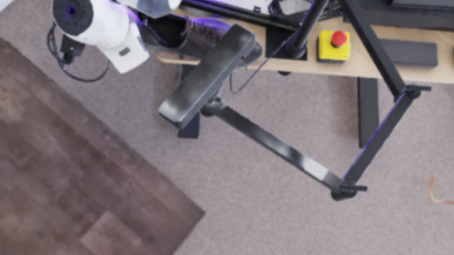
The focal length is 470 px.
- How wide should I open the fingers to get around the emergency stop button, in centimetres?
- 8.3cm
